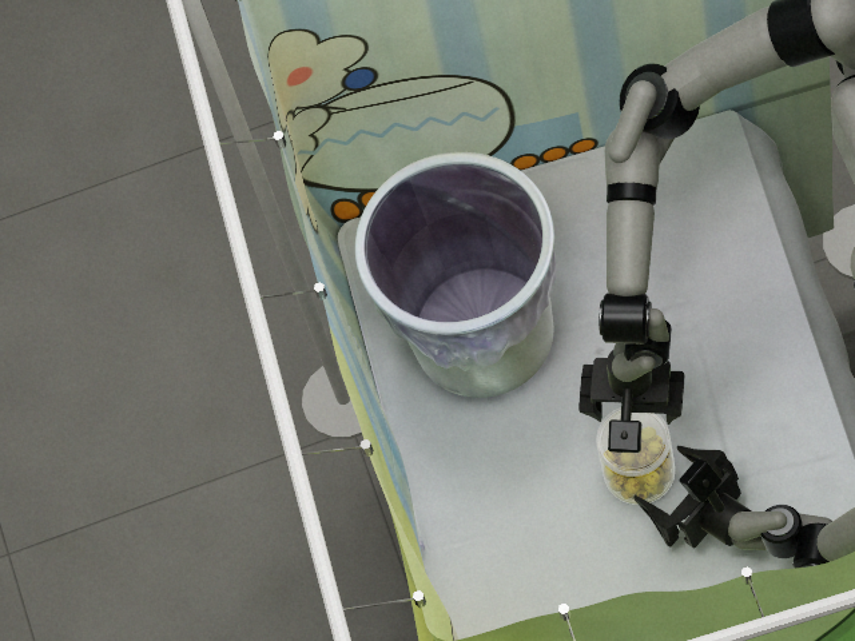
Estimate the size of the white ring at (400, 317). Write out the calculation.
Physical size ~ 26.6 cm
Opposite edges: (355, 243), (554, 243)
Size in pixels = 554 - 355 = 199 px
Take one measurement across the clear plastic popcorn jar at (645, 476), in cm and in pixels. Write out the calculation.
Physical size ~ 9.4 cm
Opposite edges: (606, 484), (674, 471)
Size in pixels = sqrt((674 - 606)**2 + (484 - 471)**2) = 69 px
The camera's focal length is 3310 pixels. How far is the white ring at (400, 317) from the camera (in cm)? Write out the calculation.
Depth = focal length * physical size / size in pixels = 3310 * 26.6 / 199 = 442.4 cm
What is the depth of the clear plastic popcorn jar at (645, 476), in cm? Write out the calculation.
Depth = focal length * physical size / size in pixels = 3310 * 9.4 / 69 = 450.9 cm
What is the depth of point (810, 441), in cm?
453.1
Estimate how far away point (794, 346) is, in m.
4.593
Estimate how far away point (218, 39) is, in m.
5.789
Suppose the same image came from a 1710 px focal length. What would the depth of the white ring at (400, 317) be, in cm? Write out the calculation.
Depth = focal length * physical size / size in pixels = 1710 * 26.6 / 199 = 228.6 cm
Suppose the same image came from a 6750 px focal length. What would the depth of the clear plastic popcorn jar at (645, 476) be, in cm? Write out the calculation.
Depth = focal length * physical size / size in pixels = 6750 * 9.4 / 69 = 919.6 cm
